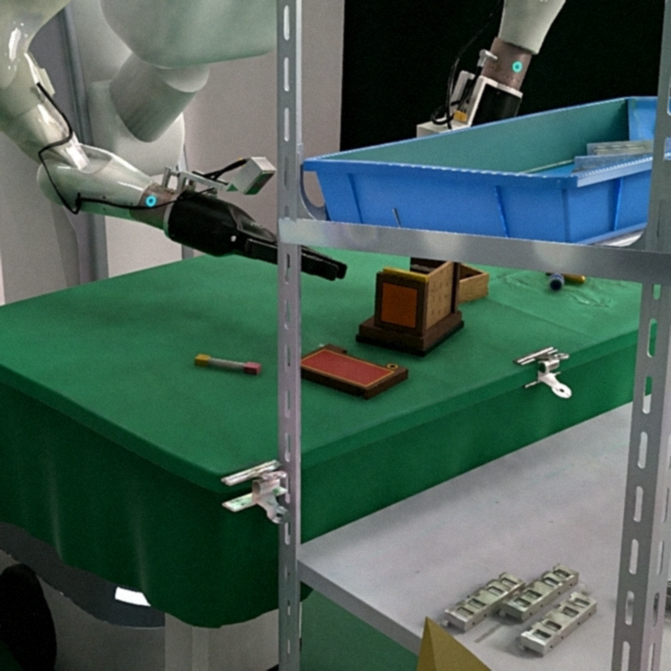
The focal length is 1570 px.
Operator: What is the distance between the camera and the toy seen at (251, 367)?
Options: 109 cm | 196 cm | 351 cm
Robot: 196 cm
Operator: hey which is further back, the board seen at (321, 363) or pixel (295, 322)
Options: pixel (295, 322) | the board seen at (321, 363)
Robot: the board seen at (321, 363)
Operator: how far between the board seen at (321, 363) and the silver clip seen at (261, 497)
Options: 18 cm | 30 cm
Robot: 30 cm
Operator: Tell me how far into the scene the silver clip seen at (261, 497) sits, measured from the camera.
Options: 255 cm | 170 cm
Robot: 170 cm
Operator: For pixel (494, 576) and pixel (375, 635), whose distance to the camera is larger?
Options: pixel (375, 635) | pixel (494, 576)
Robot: pixel (375, 635)
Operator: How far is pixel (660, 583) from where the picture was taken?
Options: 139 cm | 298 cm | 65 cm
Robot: 139 cm
